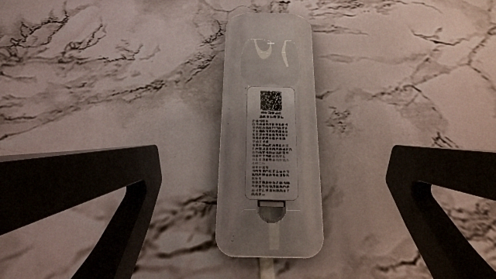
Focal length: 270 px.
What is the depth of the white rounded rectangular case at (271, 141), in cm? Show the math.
True size ≈ 12.8 cm
Edges: (269, 257), (274, 13)
Apparent size = √((274 − 269)² + (257 − 13)²) = 244 px
Depth = focal length × true size / apparent size = 270 × 12.8 / 244 = 14.2 cm
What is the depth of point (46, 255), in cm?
13.4
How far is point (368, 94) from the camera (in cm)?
16.1
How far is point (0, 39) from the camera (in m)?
0.17
